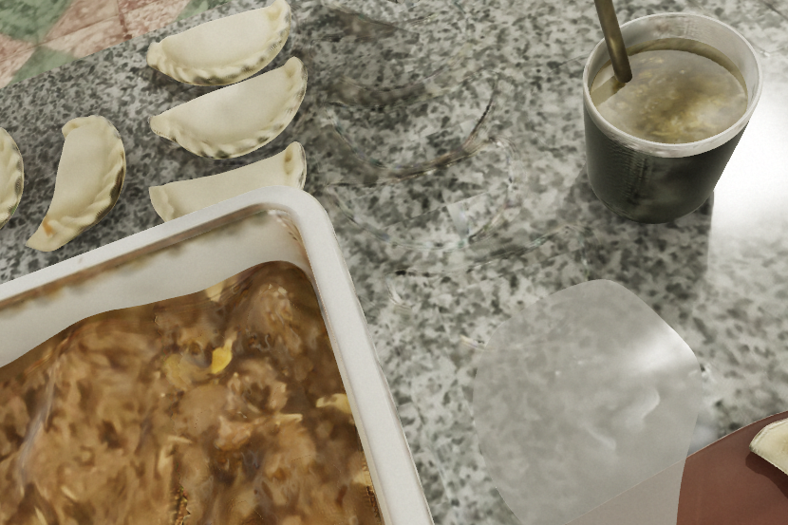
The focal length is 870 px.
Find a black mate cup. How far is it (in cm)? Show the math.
Location: (705, 72)
Edge pixels: (608, 209), (705, 16)
Apparent span = sqrt((705 - 608)^2 + (209 - 16)^2) = 216 px
Physical span: about 10.4 cm
Depth = focal length * physical span / apparent span = 870 * 10.4 / 216 = 41.9 cm
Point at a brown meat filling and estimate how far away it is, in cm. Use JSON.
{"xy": [15, 497], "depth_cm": 42.9}
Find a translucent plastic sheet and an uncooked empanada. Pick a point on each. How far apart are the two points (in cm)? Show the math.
Translucent plastic sheet: at (606, 429), depth: about 39.3 cm
Uncooked empanada: at (213, 121), depth: about 54.0 cm
Gap in the image plane: about 24.0 cm
Depth gap = 54.0 - 39.3 = 14.7 cm
Total distance = sqrt(gap in the image plane^2 + depth gap^2) = sqrt(24.0^2 + 14.7^2) = 28.1 cm
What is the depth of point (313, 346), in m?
0.41
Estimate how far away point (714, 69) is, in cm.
40.9
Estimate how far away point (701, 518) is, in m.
0.36
